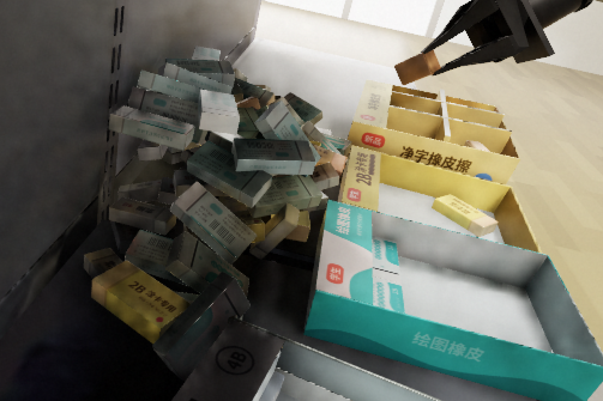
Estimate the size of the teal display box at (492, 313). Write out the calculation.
Real span ≈ 17.2 cm
Endpoints: (314, 264), (596, 342)
Apparent span = sqrt((596 - 314)^2 + (342 - 264)^2) = 293 px
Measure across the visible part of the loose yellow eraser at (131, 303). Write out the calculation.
Real span ≈ 2.8 cm
Endpoints: (120, 319), (152, 277)
Apparent span = sqrt((152 - 120)^2 + (319 - 277)^2) = 53 px
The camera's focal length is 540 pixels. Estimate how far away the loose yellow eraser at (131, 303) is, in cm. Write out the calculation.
Distance from the camera = focal length * real span / apparent span = 540 * 2.8 / 53 = 28.5 cm
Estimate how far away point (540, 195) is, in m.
1.92
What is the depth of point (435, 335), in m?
0.30
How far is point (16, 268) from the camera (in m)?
0.28
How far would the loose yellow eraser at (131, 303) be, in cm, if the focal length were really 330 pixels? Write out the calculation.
Distance from the camera = focal length * real span / apparent span = 330 * 2.8 / 53 = 17.4 cm
